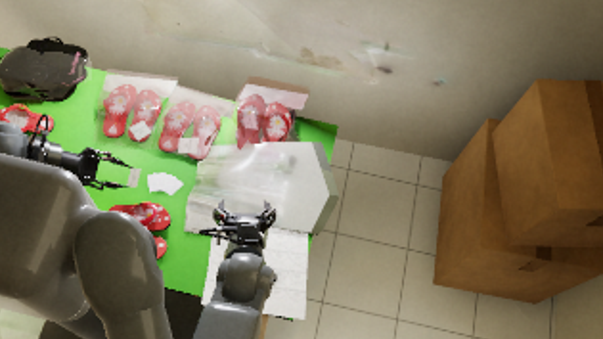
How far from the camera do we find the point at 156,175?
1.424 m

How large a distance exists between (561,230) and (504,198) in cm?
21.9

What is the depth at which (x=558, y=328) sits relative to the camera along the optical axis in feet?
6.853

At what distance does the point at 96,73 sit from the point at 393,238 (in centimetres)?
130.1

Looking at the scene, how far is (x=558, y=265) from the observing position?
5.795 ft

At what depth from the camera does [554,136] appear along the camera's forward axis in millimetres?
1600

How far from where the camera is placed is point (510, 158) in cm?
180.0

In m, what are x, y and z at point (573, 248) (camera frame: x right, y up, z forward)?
(0.880, -0.271, 1.778)

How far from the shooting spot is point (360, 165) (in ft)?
7.744

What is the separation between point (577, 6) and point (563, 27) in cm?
7.9

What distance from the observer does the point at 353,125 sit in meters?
2.304

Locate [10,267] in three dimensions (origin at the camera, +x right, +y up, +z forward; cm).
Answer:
(-37.8, -12.7, 64.7)

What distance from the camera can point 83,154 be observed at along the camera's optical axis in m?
1.224

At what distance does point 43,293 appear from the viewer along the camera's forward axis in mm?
682

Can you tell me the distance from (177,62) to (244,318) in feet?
4.983

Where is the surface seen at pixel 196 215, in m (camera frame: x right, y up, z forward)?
(-0.282, -0.128, 1.374)
